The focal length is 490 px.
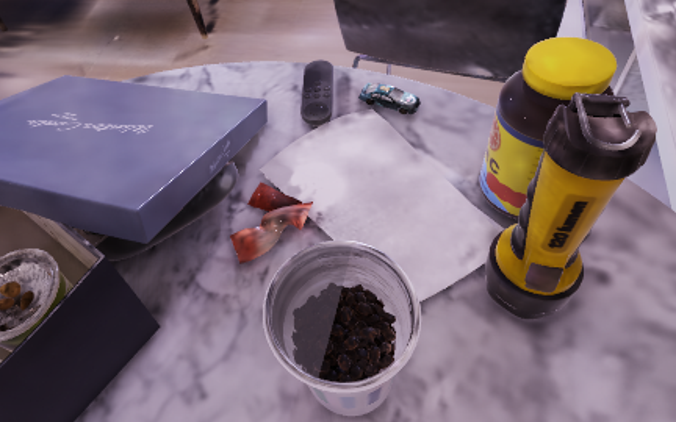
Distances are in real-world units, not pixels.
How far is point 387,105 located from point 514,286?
10.26 inches

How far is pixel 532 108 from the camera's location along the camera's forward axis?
0.391m

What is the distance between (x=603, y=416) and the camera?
39.9cm

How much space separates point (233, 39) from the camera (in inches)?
74.59

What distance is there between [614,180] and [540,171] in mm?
40

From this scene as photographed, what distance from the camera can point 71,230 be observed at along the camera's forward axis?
14.32 inches

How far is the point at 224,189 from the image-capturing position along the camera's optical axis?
48.0cm

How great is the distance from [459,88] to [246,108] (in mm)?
1263

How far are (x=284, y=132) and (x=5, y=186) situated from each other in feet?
0.991

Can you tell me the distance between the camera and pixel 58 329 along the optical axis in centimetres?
33.6

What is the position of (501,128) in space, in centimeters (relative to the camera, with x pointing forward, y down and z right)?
(42.1, -7.4, 12.7)

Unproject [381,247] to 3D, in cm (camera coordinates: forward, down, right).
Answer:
(47.2, 2.8, 3.2)

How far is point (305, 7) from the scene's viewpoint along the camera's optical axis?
1.990 metres

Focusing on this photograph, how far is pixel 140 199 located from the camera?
1.164 feet

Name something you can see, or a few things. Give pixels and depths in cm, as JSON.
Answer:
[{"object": "blue box lid", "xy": [82, 180], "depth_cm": 37.5}]
